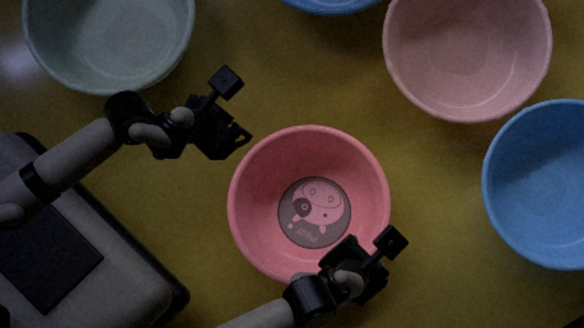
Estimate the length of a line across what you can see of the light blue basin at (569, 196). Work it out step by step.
Physical size ≈ 34.7 cm
Opposite edges: (568, 99), (568, 270)
Size in the image = 270 - 99 = 171 px
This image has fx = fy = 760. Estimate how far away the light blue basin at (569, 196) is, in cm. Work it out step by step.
Distance from the camera = focal length * physical size / size in the image = 760 * 34.7 / 171 = 154.2 cm
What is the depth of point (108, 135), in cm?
110.9
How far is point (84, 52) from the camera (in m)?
1.654
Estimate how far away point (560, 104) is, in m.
1.544
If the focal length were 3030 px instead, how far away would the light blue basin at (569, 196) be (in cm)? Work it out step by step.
Distance from the camera = focal length * physical size / size in the image = 3030 * 34.7 / 171 = 614.9 cm
